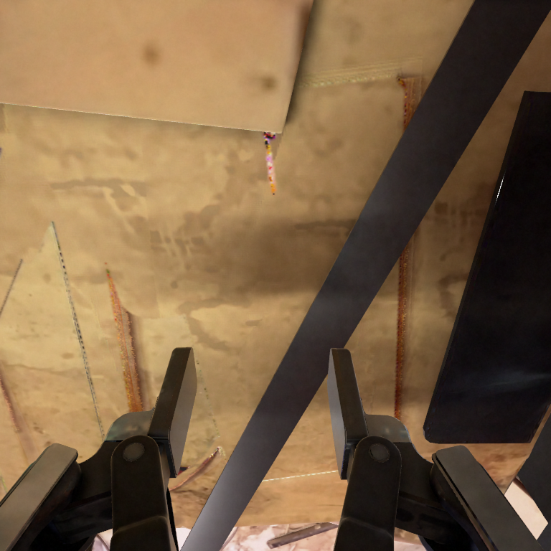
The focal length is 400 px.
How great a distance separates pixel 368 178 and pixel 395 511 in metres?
0.12

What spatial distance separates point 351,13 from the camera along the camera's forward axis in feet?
0.45

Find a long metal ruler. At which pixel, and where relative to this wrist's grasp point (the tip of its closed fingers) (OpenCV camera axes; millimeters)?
(374, 242), offset (48, -46, 25)

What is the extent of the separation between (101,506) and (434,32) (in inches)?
7.03

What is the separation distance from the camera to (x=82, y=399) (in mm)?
213

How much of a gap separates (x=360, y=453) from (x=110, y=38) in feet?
0.47

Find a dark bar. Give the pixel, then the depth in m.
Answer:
(305, 531), 1.354 m

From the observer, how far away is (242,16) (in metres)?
0.13

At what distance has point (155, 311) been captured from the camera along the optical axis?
189 millimetres

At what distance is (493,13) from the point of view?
13.8 cm

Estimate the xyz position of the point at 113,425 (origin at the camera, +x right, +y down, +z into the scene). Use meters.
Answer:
(-0.047, 0.044, 0.118)

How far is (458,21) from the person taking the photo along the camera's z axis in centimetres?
14.0

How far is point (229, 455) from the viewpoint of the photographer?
0.24 meters

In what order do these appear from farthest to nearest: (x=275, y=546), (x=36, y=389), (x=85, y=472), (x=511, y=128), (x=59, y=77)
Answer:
(x=275, y=546) > (x=36, y=389) > (x=511, y=128) > (x=59, y=77) > (x=85, y=472)

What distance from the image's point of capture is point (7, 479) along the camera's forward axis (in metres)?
0.24

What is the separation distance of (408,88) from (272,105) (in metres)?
0.05

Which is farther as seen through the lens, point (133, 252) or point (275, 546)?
point (275, 546)

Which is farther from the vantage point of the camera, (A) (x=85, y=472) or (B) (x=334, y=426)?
(B) (x=334, y=426)

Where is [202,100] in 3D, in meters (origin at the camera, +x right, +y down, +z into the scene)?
(-0.025, -0.059, 0.136)
